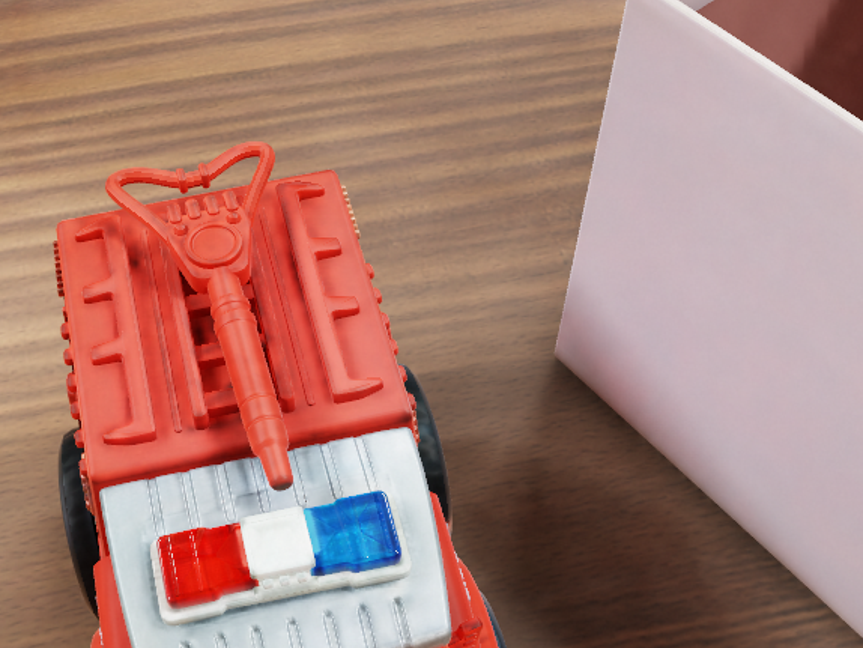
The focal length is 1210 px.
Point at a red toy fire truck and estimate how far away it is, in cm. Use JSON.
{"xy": [317, 609], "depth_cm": 14.2}
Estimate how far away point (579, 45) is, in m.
0.29
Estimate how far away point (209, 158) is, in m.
0.28
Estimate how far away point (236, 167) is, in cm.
27.5
